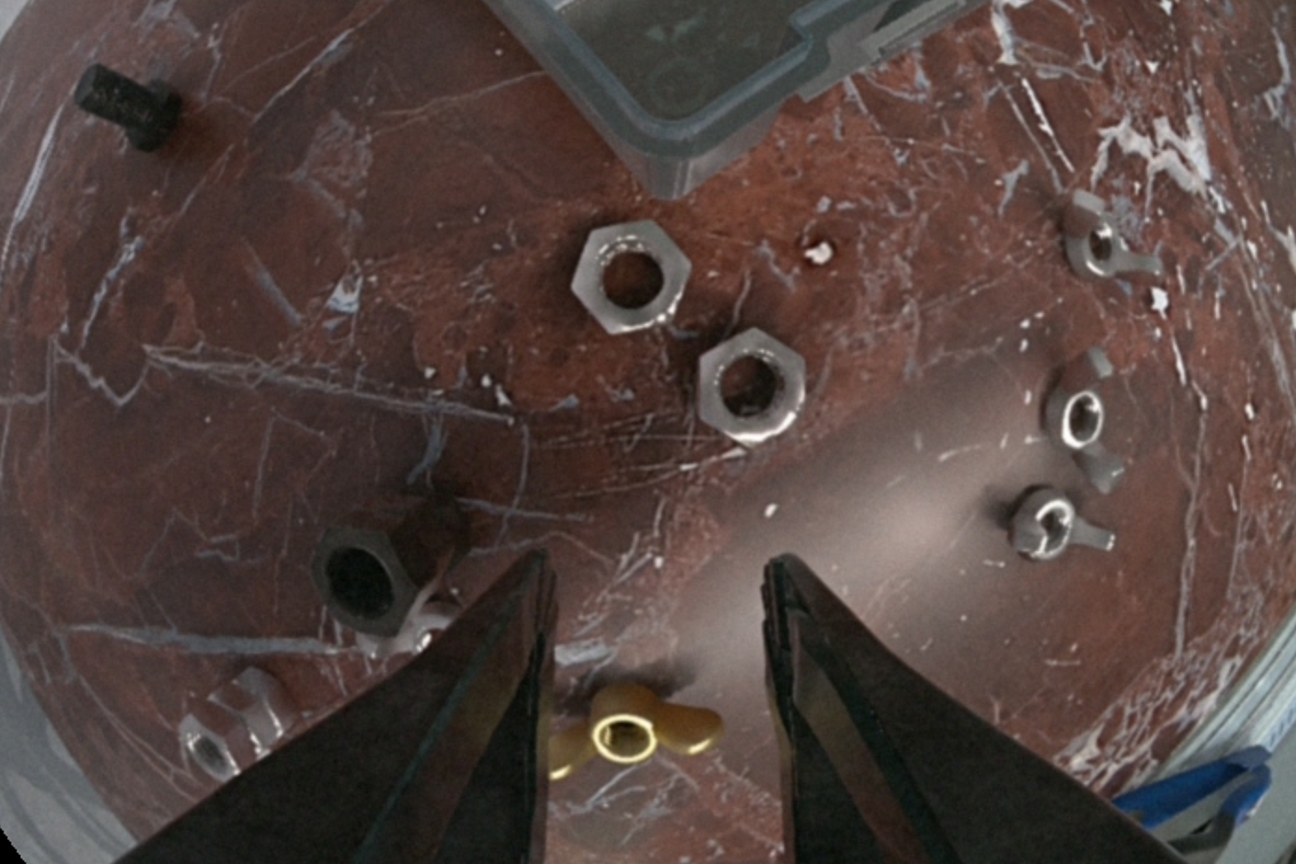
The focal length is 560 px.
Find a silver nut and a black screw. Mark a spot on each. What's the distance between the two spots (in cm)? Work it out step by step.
Silver nut: pixel (762, 429), depth ≈ 12.0 cm
Black screw: pixel (155, 107), depth ≈ 11.3 cm
Offset across the image ≈ 21.9 cm
Depth offset = 12.0 − 11.3 = 0.7 cm
Distance = √(offset across the image² + depth offset²) = √(21.9² + 0.7²) = 21.9 cm
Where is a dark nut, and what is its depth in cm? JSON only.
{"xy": [406, 548], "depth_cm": 9.7}
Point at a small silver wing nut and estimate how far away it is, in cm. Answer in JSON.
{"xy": [1092, 367], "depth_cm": 11.6}
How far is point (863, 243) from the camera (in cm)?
13.2
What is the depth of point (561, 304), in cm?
13.1
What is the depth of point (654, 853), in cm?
13.8
